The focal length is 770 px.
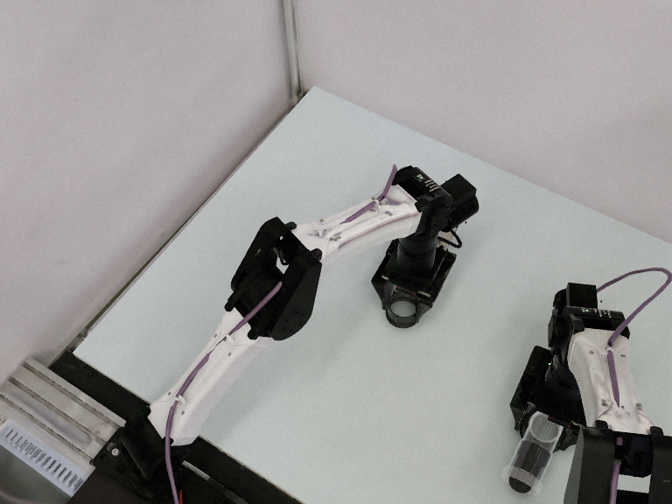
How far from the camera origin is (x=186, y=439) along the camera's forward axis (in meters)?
1.002

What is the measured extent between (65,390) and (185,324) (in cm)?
21.1

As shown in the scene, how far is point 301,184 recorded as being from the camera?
1.422m

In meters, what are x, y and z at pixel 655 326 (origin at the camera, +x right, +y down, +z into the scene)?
(0.514, 0.120, 1.238)

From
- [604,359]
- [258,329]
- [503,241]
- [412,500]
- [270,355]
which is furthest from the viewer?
[503,241]

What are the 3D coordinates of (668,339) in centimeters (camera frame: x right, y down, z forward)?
(52.8, 14.0, 122.4)

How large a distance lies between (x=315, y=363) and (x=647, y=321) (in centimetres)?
54.1

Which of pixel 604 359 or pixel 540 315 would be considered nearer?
pixel 604 359

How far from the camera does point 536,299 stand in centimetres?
127.2

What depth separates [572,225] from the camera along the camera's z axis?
1354mm

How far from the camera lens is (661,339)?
1225 millimetres

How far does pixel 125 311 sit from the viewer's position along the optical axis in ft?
4.195

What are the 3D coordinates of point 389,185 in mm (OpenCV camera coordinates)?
(70, -87, 1005)

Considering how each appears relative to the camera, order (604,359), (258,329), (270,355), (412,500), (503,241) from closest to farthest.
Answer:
(604,359)
(258,329)
(412,500)
(270,355)
(503,241)

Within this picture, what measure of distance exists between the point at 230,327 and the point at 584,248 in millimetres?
675

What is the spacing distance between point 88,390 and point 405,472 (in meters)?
0.513

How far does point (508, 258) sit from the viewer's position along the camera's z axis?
4.326 ft

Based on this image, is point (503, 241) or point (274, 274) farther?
point (503, 241)

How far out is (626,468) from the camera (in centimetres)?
76.0

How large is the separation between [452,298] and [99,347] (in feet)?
1.908

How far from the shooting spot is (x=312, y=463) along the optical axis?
112.7cm

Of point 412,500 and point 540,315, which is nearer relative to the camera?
point 412,500

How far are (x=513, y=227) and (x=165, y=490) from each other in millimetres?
723
